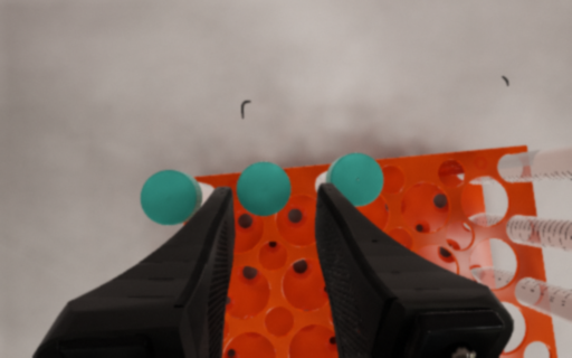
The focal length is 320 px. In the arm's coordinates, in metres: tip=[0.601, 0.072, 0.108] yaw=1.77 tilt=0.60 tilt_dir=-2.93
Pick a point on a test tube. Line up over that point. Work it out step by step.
Test tube: pixel (552, 165)
Going straight down, the gripper lands at: (273, 201)
Error right in the image ≈ 0.134 m
Error up in the image ≈ 0.016 m
Image right, in the arm's axes = (cos(yaw), sin(yaw)) = (cos(1.77), sin(1.77)) = (-0.198, 0.980)
Image up, in the arm's axes = (-sin(yaw), cos(yaw)) = (-0.980, -0.198)
Move = error right × image right + error up × image up = 0.134 × (-0.198, 0.980) + 0.016 × (-0.980, -0.198) = (-0.042, 0.128) m
Target = tip + move = (0.601, 0.072) + (-0.042, 0.128) = (0.559, 0.200) m
Distance to move = √((-0.042)² + 0.128²) = 0.135 m
Lined up before moving (within 0.02 m)? 0.135 ≥ 0.02, so no
